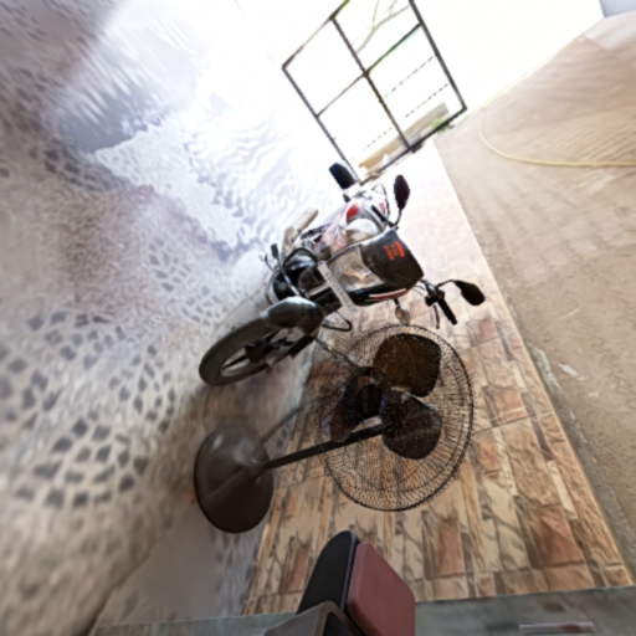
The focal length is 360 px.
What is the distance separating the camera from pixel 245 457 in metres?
1.603

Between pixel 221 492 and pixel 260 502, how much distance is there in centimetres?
21.8

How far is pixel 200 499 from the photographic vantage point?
56.25 inches

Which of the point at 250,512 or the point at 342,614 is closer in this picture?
the point at 342,614

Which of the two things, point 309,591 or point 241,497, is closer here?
point 309,591

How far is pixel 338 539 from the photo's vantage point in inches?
4.23

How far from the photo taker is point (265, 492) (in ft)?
5.437

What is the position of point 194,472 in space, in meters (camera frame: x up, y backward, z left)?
(-0.631, -1.473, 0.504)

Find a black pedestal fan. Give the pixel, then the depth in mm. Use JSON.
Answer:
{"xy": [236, 451], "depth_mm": 1613}

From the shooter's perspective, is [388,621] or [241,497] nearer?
[388,621]

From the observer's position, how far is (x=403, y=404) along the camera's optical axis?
109.9cm

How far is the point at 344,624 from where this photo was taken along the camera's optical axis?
81mm

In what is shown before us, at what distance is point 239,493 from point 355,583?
1.622 meters

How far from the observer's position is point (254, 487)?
1.573 m

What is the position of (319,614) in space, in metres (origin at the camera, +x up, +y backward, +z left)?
(-0.064, -0.078, 0.000)

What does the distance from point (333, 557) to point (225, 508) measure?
5.205 ft

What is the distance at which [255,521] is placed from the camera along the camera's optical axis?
5.162 ft

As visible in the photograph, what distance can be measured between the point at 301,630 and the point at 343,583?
16mm
